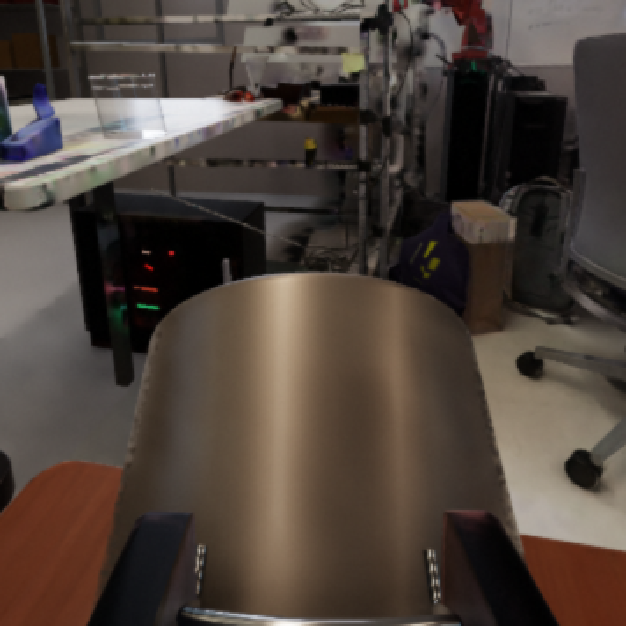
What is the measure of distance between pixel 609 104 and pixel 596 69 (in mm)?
81

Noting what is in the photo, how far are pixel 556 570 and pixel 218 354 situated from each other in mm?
163

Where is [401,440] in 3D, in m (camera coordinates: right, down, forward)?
(0.015, 0.019, 0.094)

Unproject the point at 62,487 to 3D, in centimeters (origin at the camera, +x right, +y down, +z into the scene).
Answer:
(-10.8, 6.6, 22.6)

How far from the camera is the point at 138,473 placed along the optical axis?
0.342 ft

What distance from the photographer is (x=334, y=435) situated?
0.091m

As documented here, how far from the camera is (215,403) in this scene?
0.098 m

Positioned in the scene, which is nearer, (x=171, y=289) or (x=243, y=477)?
(x=243, y=477)

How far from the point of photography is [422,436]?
9.6 centimetres

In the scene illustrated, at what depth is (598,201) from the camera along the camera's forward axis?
1104mm

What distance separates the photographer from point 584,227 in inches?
45.96

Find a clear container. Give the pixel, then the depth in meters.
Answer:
(125, 108), 0.681 meters

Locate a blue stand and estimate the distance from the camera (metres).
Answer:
[41,143], 0.580 metres

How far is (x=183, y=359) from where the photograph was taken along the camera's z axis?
0.107m

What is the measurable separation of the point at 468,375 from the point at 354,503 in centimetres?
4.2

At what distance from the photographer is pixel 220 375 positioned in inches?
3.93

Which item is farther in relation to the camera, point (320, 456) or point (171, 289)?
point (171, 289)
